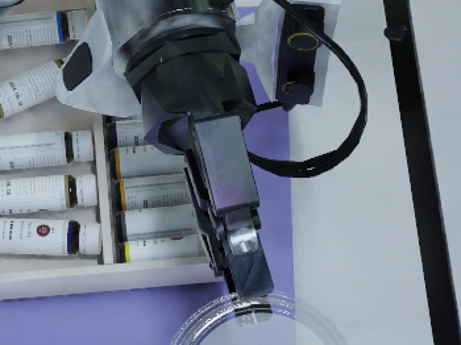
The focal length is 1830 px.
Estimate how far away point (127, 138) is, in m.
1.289
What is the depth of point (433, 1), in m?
1.370
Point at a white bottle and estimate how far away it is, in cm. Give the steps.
Pixel: (28, 156)
Edges: (26, 134), (28, 167)
Span in the image = sqrt((28 - 26)^2 + (167 - 134)^2) = 33 px
True span ≈ 2.3 cm
Depth = focal length * true span / span in the image = 1830 * 2.3 / 33 = 127.5 cm
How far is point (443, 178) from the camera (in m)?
1.284
